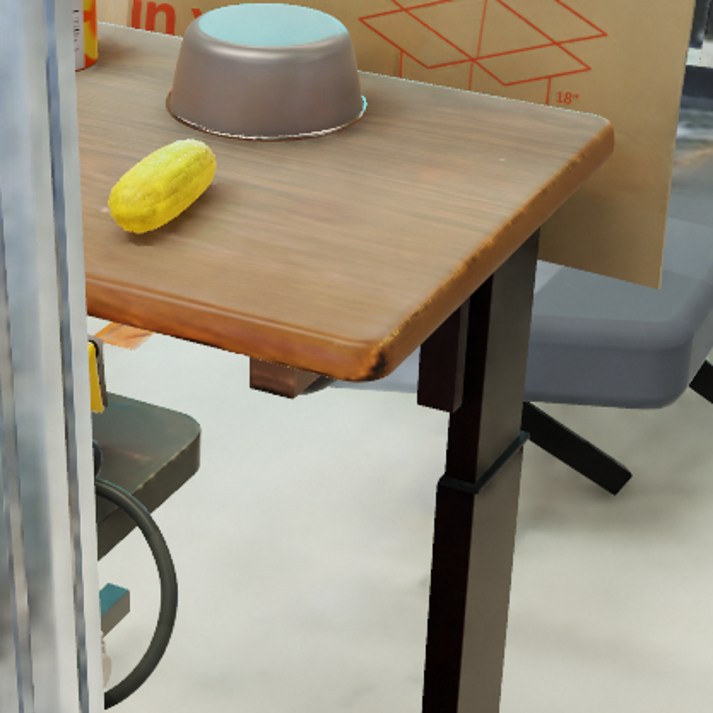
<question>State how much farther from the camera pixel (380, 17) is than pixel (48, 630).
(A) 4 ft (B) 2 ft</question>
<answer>B</answer>
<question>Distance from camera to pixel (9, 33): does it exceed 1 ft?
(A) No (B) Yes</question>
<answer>B</answer>
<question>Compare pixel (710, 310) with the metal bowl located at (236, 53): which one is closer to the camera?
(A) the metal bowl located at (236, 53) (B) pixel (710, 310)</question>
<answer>A</answer>
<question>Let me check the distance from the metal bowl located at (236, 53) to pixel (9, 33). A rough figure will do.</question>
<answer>2 ft</answer>
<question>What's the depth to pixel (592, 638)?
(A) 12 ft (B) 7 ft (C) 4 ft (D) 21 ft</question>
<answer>B</answer>
